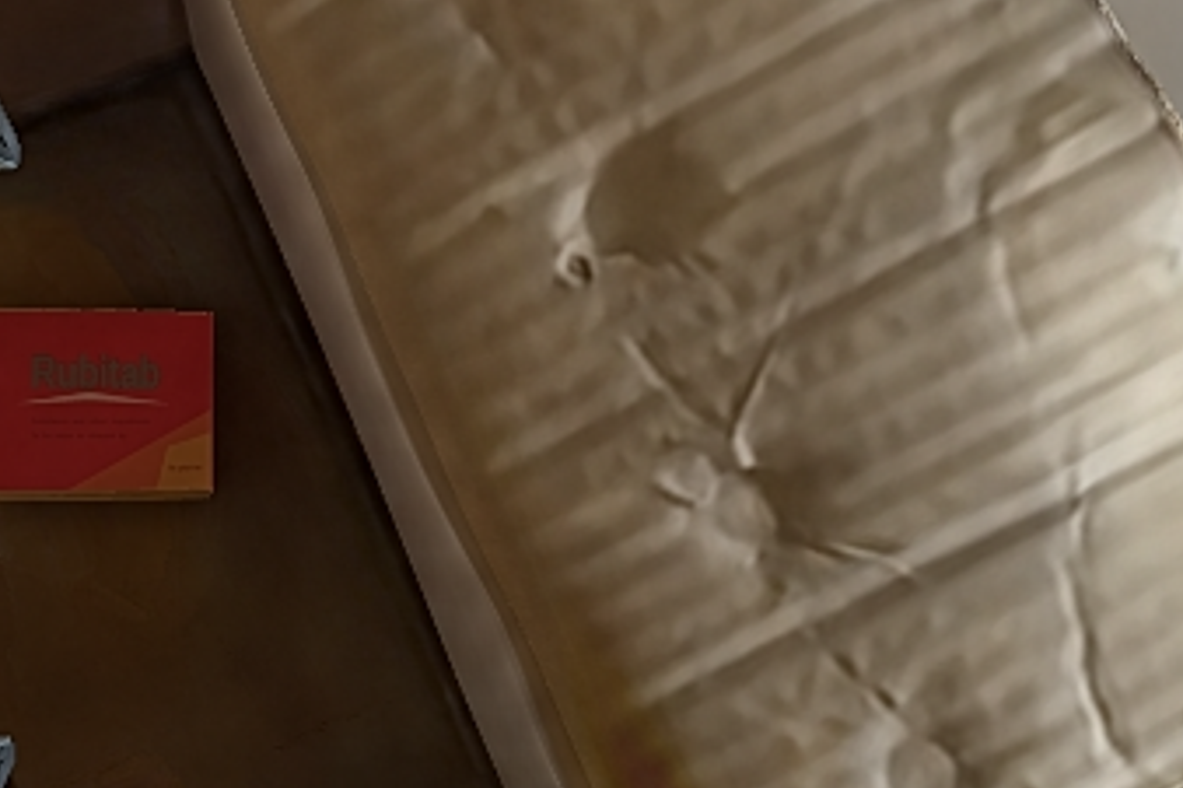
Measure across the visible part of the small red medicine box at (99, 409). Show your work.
Actual size ≈ 5.7 cm
Edges: (99, 309), (99, 499)
Size in pixels = 499 − 309 = 190 px
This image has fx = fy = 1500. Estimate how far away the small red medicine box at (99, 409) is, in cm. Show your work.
Depth = focal length × actual size ÷ size in pixels = 1500 × 5.7 ÷ 190 = 45.0 cm
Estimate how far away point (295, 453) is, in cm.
48.5
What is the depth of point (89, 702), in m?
0.47
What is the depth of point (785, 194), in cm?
25.4
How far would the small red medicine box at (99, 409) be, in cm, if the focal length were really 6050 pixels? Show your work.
Depth = focal length × actual size ÷ size in pixels = 6050 × 5.7 ÷ 190 = 181.5 cm
